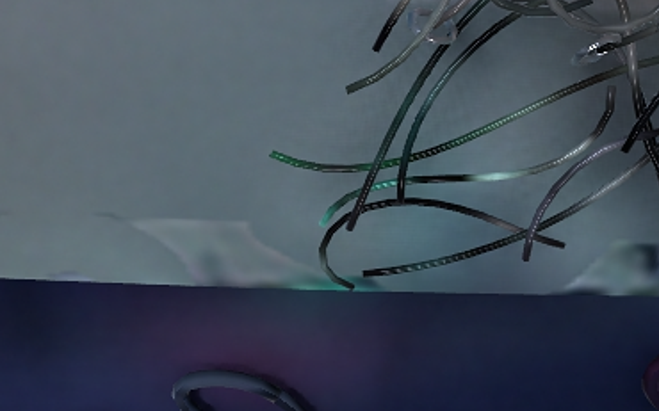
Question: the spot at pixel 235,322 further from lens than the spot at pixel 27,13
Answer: yes

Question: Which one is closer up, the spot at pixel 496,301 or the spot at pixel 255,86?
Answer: the spot at pixel 255,86

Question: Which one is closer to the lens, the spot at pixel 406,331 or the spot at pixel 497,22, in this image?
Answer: the spot at pixel 497,22

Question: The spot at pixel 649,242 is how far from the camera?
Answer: about 0.109 m

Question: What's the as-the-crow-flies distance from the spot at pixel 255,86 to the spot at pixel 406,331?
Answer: about 0.040 m

